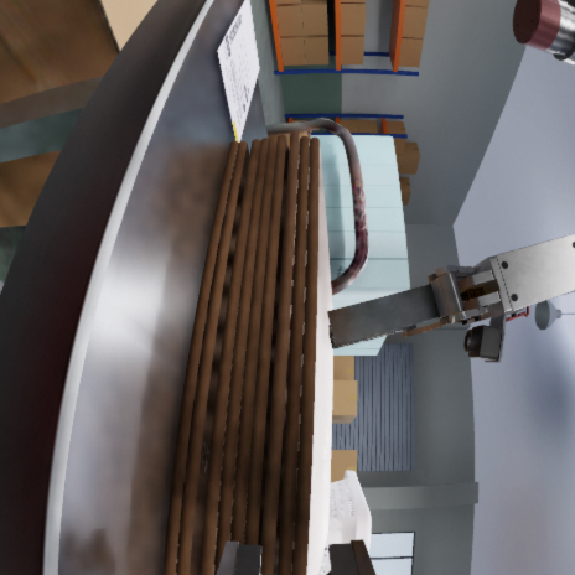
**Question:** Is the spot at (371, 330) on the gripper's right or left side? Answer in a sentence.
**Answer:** The lateral correction needed for the spot at (371, 330) is to the right.

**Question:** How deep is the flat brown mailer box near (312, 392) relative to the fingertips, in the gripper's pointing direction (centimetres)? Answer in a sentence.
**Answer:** Along where the gripper points, the separation between its tips and the flat brown mailer box near (312, 392) is 5.9 cm.

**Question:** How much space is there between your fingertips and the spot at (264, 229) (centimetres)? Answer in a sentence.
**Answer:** The distance separating the spot at (264, 229) from the fingertips is 15.7 cm.

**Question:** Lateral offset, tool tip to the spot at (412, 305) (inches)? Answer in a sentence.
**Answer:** In the left-right direction, the spot at (412, 305) is displaced from the claw by 2.9 in to the right.

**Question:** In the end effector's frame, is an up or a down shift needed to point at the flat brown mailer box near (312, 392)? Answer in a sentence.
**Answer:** To aim directly at the flat brown mailer box near (312, 392), the end effector must shift, in its own frame, up.

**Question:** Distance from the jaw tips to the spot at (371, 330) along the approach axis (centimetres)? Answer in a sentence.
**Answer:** Along the gripper's pointing direction, the spot at (371, 330) lies ahead of the fingertips by 12.7 cm.

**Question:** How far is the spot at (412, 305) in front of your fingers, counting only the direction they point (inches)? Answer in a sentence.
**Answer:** Only counting the approach direction, the spot at (412, 305) is forward of the fingertip plane by 5.0 in.

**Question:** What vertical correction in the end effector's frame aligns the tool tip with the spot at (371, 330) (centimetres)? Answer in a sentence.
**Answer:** For the arm to point straight at the spot at (371, 330), its up/down shift in the end effector's frame is 5.2 cm up.

